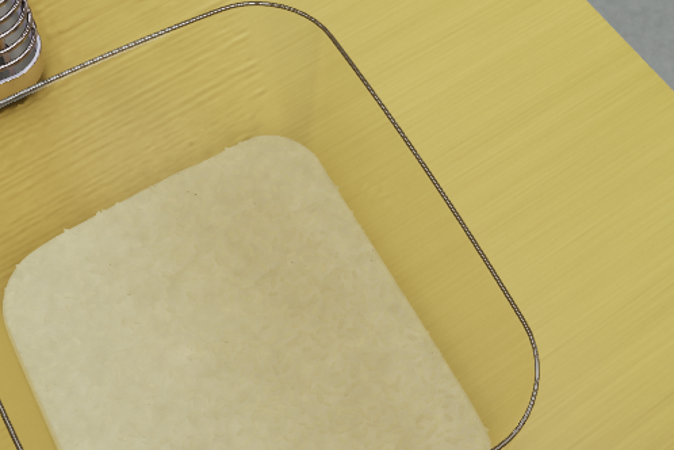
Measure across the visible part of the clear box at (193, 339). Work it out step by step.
Actual span ≈ 16.8 cm
Opposite edges: (9, 432), (455, 209)
Span in the image = √((455 - 9)² + (432 - 209)²) = 499 px
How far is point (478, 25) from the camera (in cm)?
64.1
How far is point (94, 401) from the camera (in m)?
0.517
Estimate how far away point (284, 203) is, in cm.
55.9
